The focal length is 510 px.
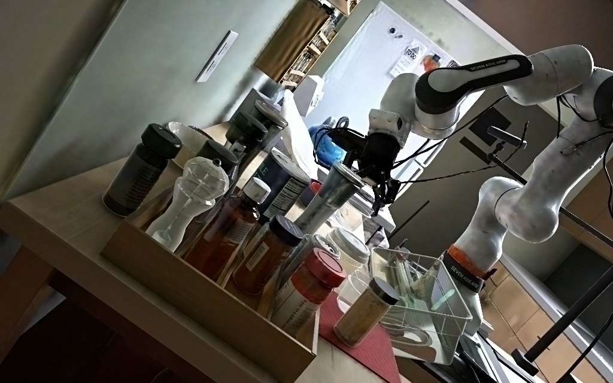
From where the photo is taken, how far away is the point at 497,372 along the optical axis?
137.5cm

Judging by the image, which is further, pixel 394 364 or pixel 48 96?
pixel 394 364

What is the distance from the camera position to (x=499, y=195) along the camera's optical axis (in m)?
1.268

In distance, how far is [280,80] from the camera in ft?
4.559

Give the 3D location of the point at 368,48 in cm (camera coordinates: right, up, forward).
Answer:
(33.6, 77.7, 275.3)

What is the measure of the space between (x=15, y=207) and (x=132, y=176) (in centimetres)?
14.0

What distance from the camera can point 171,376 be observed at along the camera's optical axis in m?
0.781

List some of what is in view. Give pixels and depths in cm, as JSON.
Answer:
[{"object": "brown bottle", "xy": [228, 218], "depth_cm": 61.1}, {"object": "dark jar", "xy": [147, 166], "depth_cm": 63.4}, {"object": "paprika jar", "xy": [257, 264], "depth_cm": 67.5}, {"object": "clear mill", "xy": [187, 204], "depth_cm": 59.3}]

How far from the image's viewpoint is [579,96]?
3.858ft

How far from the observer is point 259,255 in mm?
674

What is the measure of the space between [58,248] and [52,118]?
138mm

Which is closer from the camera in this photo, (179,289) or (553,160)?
(179,289)

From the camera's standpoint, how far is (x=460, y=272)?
1270mm

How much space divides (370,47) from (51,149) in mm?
2400

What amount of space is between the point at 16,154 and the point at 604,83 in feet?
3.737

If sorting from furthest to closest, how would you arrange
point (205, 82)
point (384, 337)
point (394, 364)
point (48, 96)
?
point (205, 82) > point (384, 337) > point (394, 364) > point (48, 96)

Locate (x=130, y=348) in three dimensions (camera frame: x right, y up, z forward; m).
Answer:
(-0.303, -0.270, 0.872)

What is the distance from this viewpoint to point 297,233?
680 millimetres
